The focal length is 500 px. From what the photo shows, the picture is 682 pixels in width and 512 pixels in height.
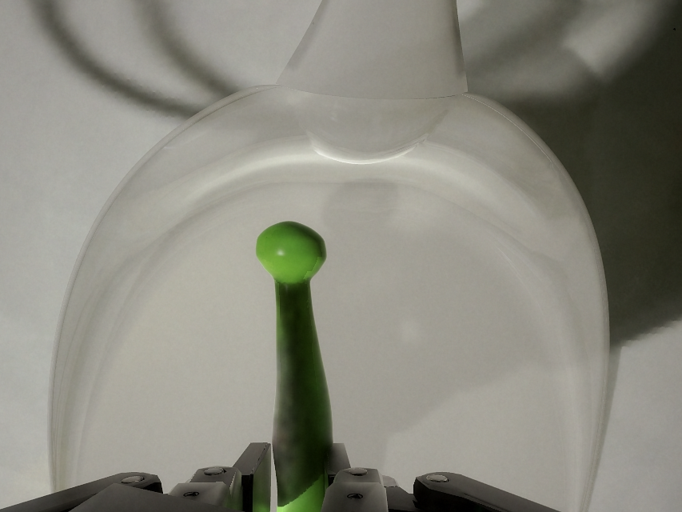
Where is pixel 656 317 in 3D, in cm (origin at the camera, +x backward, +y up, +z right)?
(-18.9, -2.3, 11.7)

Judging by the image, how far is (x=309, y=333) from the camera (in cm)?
14.2

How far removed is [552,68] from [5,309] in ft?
0.649

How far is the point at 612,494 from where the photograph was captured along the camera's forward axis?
206 millimetres

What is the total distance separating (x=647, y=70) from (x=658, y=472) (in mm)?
156

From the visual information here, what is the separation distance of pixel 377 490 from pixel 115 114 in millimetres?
132

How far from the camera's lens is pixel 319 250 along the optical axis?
13.5 cm

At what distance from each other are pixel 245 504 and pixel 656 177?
16.8 cm

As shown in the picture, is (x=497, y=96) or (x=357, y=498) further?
(x=497, y=96)

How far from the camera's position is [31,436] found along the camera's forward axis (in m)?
0.178

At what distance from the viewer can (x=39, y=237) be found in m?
0.162

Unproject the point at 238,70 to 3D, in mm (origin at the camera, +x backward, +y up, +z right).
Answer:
(-156, 58, -32)

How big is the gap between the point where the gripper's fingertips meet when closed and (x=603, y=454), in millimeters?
124

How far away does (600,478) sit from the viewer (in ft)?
0.670

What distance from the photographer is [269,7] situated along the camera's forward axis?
0.499ft

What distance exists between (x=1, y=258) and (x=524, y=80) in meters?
0.181

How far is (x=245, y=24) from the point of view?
0.153m

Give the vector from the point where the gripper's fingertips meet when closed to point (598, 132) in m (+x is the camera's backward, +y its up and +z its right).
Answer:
(-0.008, 0.112, 0.100)

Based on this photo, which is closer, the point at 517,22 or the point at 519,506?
the point at 519,506

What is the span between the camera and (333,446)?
15.7 centimetres

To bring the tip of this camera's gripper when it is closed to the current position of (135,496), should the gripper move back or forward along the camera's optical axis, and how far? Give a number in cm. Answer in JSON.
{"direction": "back", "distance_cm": 12.4}

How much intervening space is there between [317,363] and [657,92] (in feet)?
0.468

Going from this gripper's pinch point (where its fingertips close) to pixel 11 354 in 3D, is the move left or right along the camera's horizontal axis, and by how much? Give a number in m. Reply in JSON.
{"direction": "left", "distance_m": 0.100}

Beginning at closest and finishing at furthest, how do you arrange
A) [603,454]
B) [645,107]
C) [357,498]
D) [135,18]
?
[357,498] < [135,18] < [645,107] < [603,454]

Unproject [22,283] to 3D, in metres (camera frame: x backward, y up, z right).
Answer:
(-0.165, -0.009, -0.107)

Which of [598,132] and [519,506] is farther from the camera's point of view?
[598,132]

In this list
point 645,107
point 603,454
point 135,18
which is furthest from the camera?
point 603,454
